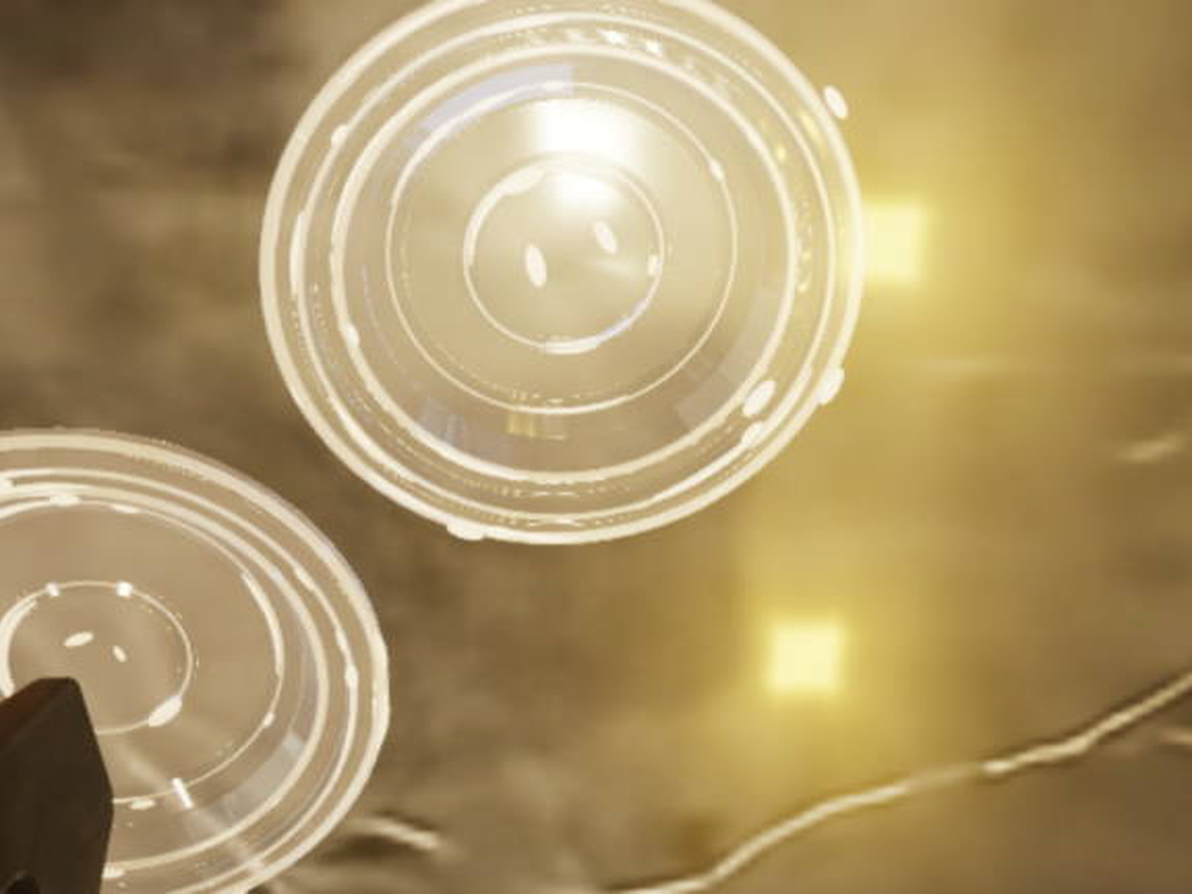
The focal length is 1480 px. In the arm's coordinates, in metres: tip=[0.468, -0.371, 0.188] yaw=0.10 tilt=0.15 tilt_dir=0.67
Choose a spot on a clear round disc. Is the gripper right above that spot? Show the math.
Clear round disc: pixel (613, 243)
Where the gripper would land: (539, 232)
Offset right in the image ≈ 0.011 m
Offset up in the image ≈ -0.002 m
Image right, in the arm's axes = (cos(yaw), sin(yaw)) = (cos(0.10), sin(0.10)) = (0.995, 0.100)
Image up, in the arm's axes = (-sin(yaw), cos(yaw)) = (-0.100, 0.995)
Move = offset right * image right + offset up * image up = 0.011 * (0.995, 0.100) + (-0.002) * (-0.100, 0.995) = (0.011, -0.001) m
New position = tip + move = (0.468, -0.371) + (0.011, -0.001) = (0.479, -0.372) m
Distance to move = sqrt(0.011^2 + (-0.001)^2) = 0.011 m
Lined up (within 0.02 m)? 0.011 < 0.02, so yes
